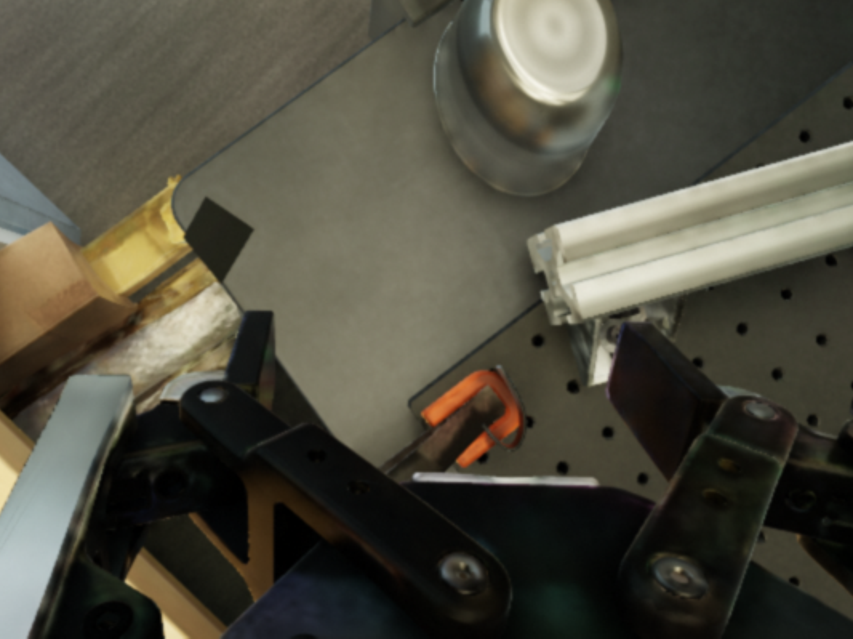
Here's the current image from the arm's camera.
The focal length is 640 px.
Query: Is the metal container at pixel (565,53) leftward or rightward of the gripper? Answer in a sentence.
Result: Pretty sure it's right.
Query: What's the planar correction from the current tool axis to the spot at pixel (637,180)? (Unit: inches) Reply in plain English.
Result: Needs 4.4 inches to the right and 0.3 inches up to point at the spot at pixel (637,180).
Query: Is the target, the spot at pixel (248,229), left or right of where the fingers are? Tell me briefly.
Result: Looks like left.
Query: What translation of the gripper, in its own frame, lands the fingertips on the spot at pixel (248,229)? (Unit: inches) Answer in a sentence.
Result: In the end effector's own frame, reaching the spot at pixel (248,229) takes a move of 2.7 inches to the left, 0.5 inches down and 5.1 inches forward.
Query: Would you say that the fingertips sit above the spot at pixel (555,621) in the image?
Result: Yes.
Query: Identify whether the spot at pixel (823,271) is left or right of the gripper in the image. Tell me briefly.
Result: Hmm, right.
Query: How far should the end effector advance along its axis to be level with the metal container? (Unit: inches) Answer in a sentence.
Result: That'd be 4.0 inches.
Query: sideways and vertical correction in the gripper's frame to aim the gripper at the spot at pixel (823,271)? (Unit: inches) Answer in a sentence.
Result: To line the gripper up with the spot at pixel (823,271) in its own frame, it should move 7.5 inches to the right and 1.0 inches down.
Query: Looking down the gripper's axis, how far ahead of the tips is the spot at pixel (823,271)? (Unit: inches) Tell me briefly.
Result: 4.4 inches along the approach axis.
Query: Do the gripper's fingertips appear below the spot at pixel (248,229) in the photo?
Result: Yes.
